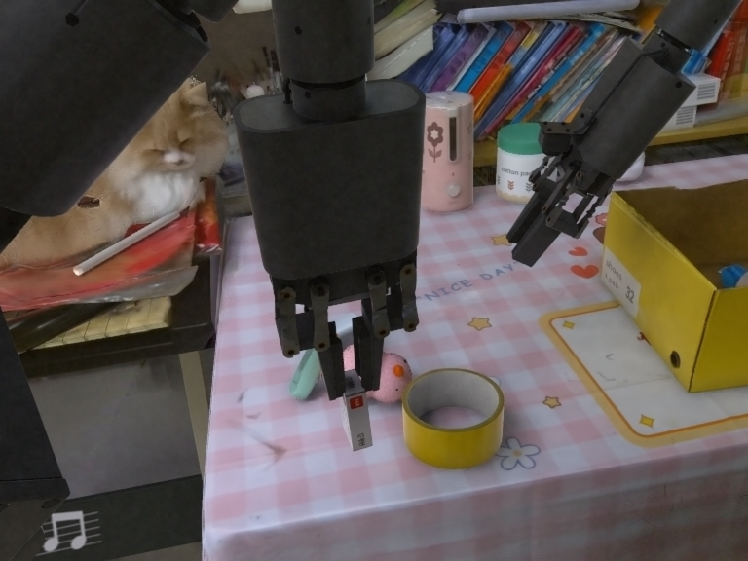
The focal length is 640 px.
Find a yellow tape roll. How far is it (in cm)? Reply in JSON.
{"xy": [425, 441], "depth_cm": 54.1}
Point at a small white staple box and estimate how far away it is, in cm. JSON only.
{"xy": [355, 401], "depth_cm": 45.4}
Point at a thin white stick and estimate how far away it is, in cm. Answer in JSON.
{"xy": [88, 262], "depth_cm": 75.6}
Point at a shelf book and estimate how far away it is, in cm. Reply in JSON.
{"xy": [507, 46], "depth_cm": 102.5}
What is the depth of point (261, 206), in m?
0.336
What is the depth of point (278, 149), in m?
0.311
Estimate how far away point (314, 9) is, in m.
0.275
